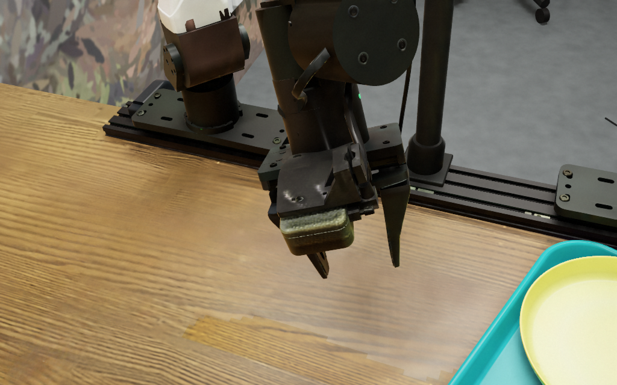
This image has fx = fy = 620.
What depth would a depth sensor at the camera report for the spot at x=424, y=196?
approximately 67.4 centimetres
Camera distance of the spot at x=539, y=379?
approximately 51.0 centimetres
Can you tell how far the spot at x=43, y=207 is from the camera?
approximately 71.9 centimetres
